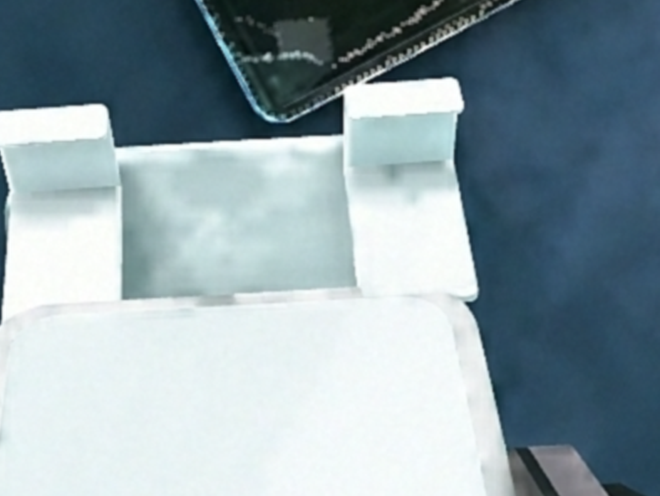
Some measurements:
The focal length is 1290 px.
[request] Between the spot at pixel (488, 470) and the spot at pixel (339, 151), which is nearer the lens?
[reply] The spot at pixel (488, 470).
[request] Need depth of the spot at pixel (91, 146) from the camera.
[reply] Approx. 0.180 m.
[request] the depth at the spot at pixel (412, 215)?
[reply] Approx. 0.180 m.
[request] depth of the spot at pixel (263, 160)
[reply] Approx. 0.192 m.
